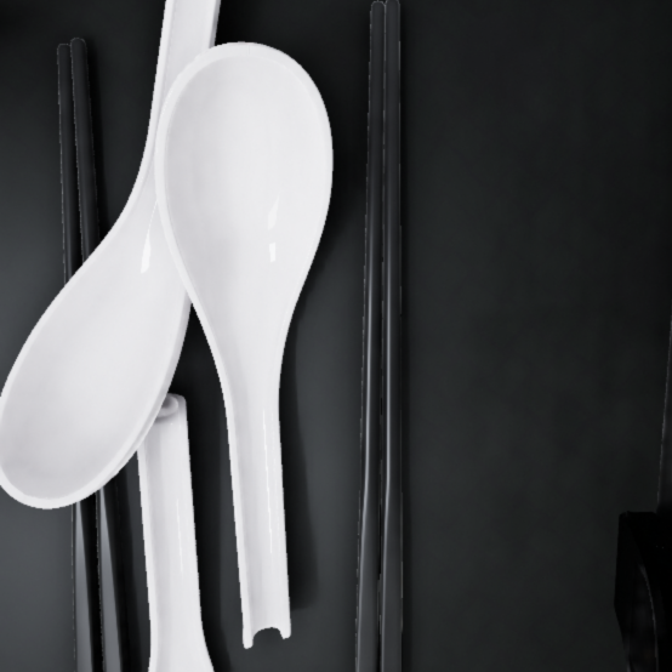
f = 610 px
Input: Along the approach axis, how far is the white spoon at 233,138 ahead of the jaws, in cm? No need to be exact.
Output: 4 centimetres.
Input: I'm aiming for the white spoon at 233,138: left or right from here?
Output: Left.
